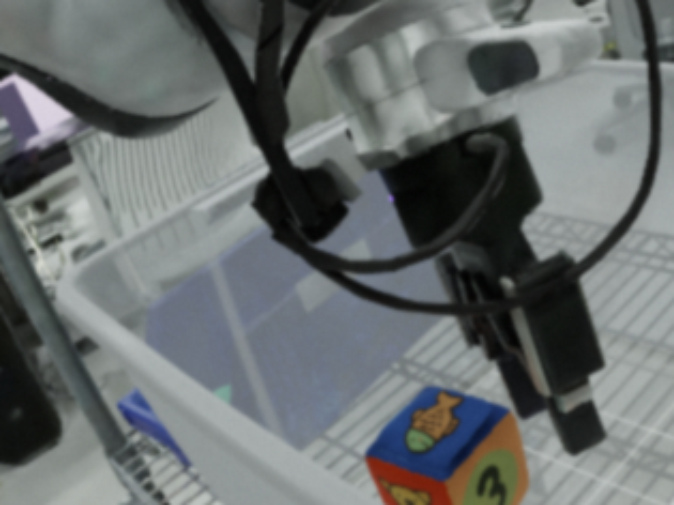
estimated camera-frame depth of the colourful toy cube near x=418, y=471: 52 centimetres.
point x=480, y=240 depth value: 38 centimetres.
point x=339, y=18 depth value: 31 centimetres.
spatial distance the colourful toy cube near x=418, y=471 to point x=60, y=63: 33 centimetres.
